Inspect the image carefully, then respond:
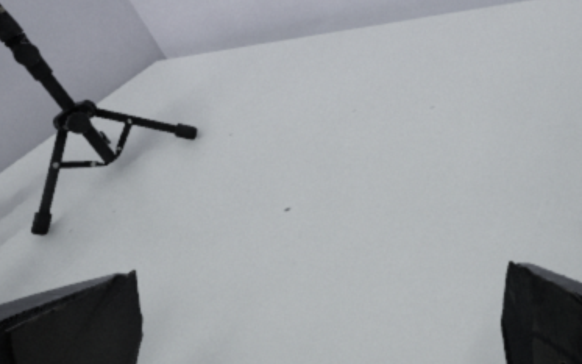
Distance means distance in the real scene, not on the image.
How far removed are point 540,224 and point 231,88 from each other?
453 millimetres

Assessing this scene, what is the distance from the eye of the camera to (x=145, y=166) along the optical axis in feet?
1.803

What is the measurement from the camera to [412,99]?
1.340 ft

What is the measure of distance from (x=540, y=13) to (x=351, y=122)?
0.206m

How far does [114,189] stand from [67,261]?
0.328 feet

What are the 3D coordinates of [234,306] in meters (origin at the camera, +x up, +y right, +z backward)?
(-0.074, -0.032, -0.313)

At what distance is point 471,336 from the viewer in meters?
0.224

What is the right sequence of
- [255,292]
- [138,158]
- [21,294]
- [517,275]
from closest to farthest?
1. [517,275]
2. [255,292]
3. [21,294]
4. [138,158]

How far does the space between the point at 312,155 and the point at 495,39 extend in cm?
19.9

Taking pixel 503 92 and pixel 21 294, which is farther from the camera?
pixel 21 294

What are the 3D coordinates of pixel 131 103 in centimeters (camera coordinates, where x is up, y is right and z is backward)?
(12.1, -23.7, -76.8)

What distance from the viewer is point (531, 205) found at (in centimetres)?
26.3

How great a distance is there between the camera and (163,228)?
0.427 m

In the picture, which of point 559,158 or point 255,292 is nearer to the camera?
point 559,158

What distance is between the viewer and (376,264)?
284mm

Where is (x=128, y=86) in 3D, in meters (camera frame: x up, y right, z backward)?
(0.166, -0.271, -0.862)

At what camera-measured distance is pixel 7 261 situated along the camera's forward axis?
513 mm

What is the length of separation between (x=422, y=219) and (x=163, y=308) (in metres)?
0.179

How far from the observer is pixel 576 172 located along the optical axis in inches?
10.44

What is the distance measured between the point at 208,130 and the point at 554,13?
0.368 m

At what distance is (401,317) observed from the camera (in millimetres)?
250

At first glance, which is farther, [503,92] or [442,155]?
[503,92]

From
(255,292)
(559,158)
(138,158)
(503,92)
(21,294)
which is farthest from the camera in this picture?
(138,158)
